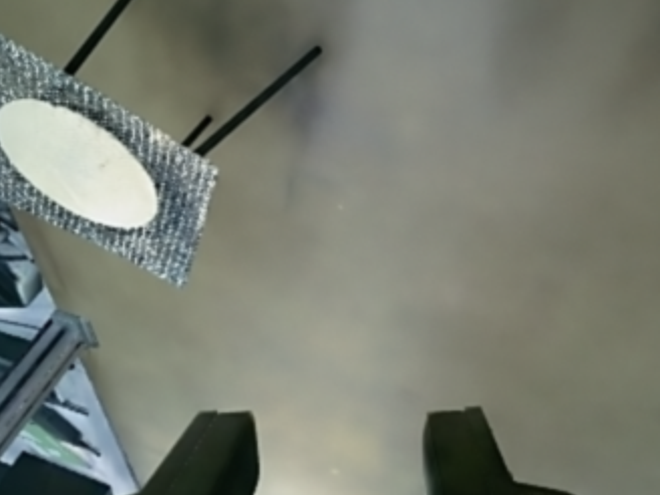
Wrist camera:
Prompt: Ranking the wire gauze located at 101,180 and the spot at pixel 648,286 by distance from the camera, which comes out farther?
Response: The spot at pixel 648,286.

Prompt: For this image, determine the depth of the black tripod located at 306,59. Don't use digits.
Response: Three hundred forty-six millimetres.

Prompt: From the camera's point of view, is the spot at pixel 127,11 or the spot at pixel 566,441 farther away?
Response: The spot at pixel 566,441.

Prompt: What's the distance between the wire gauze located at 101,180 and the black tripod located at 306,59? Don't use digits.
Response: One hundred thirty-three millimetres.

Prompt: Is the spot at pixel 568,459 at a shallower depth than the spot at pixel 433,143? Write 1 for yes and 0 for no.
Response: 0

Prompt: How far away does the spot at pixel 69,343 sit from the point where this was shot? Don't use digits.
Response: Seven hundred eighty-nine millimetres.

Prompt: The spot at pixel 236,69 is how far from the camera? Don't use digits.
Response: Three hundred ninety-three millimetres.

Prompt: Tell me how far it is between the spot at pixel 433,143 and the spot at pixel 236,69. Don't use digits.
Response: One hundred thirty-eight millimetres.

